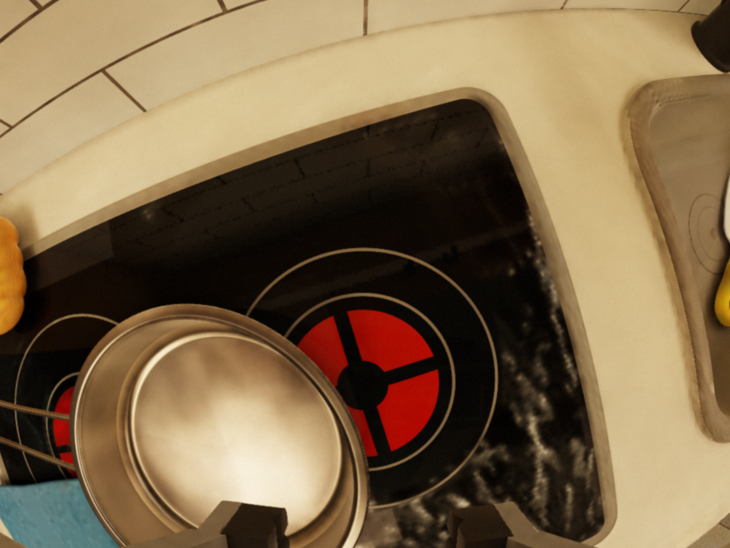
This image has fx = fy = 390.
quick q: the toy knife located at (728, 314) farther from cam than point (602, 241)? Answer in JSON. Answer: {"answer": true}
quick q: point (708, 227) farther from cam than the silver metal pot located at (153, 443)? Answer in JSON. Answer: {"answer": true}
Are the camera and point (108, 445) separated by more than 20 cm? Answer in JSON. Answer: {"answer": false}
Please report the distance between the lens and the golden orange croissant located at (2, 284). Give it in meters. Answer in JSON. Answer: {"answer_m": 0.113}
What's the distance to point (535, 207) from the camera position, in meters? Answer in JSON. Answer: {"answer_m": 0.130}
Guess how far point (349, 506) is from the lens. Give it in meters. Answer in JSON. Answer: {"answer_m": 0.101}
